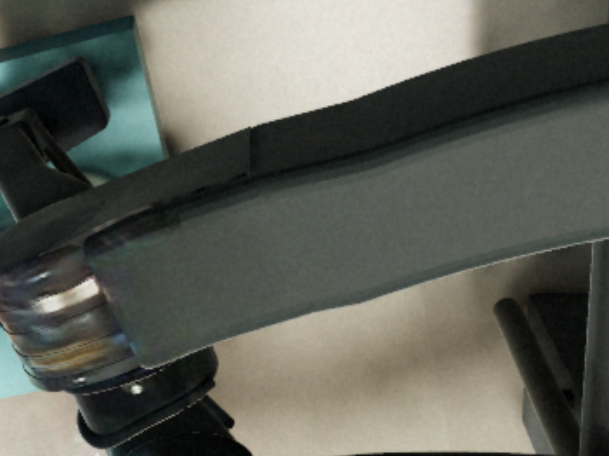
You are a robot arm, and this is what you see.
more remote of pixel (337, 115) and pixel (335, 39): pixel (335, 39)
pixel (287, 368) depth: 1.32 m
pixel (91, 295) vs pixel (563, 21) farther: pixel (563, 21)
